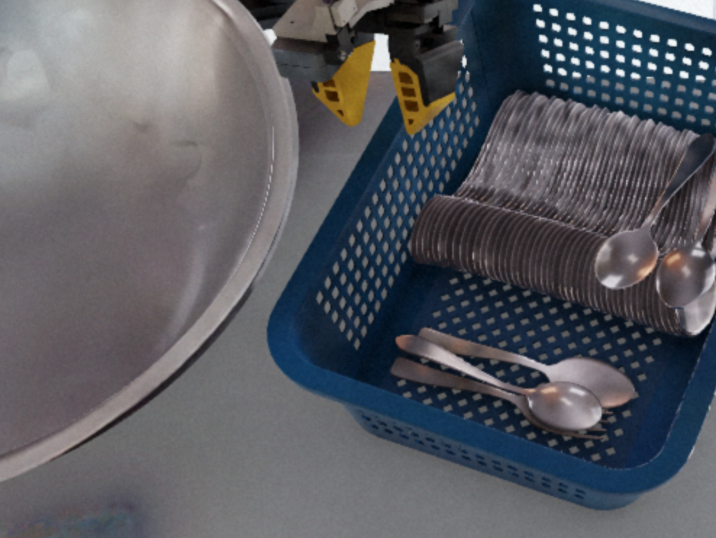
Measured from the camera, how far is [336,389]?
104.9 cm

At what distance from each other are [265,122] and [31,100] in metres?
0.29

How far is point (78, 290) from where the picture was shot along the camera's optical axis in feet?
4.13

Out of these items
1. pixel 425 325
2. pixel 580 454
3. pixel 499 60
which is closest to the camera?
pixel 580 454

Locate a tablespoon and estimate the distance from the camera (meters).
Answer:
(532,203), 1.223 meters

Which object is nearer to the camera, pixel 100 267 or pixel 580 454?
pixel 580 454

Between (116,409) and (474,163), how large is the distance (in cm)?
39.2

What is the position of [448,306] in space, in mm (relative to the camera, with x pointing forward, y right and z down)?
(1205, 68, 28)

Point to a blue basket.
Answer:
(496, 73)

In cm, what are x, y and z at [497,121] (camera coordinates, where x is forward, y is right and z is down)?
(128.2, 11.1, -11.8)

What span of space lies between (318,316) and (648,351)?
0.24 metres

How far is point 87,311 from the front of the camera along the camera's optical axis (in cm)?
124.7

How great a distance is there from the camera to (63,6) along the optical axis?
133.8 cm

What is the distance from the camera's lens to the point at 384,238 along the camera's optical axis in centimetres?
117.9

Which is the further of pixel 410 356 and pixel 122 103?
pixel 122 103

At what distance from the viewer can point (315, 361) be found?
1111mm

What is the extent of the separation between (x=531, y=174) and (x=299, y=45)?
0.26 metres

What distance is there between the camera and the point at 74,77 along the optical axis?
1359 mm

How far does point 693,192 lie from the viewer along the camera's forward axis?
3.975 feet
